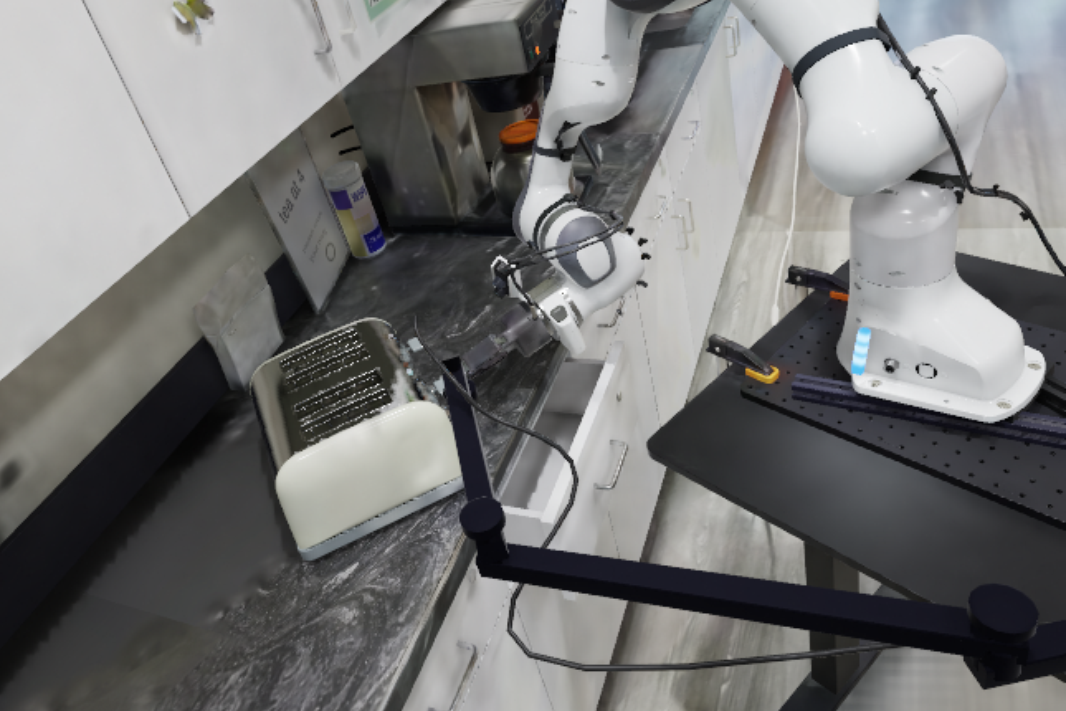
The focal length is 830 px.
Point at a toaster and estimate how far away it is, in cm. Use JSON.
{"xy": [351, 405], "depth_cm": 112.0}
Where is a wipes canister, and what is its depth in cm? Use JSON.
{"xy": [362, 247], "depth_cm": 180.2}
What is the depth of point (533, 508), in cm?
136.0
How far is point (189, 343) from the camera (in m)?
1.49
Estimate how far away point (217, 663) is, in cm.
104.3
